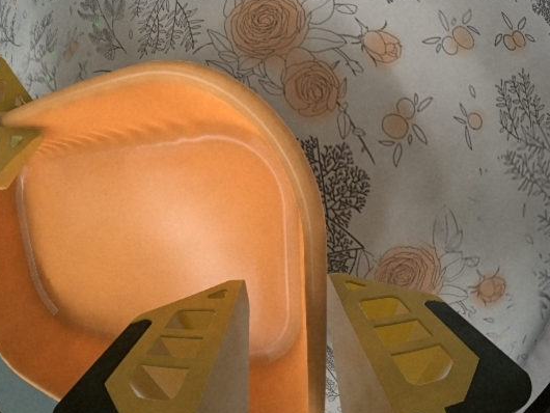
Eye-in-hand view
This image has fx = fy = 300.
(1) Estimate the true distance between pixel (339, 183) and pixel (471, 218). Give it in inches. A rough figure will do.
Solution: Approximately 3 inches.
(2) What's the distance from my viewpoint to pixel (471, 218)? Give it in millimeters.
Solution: Roughly 126 millimeters from the viewpoint.
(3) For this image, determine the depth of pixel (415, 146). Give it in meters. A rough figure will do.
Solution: Around 0.13 meters.
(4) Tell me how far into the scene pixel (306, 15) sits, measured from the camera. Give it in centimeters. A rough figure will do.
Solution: 12 centimeters, roughly.
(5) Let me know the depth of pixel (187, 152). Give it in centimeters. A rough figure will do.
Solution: The camera is 14 centimeters from pixel (187, 152).
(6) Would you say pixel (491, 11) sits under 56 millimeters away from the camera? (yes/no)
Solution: no
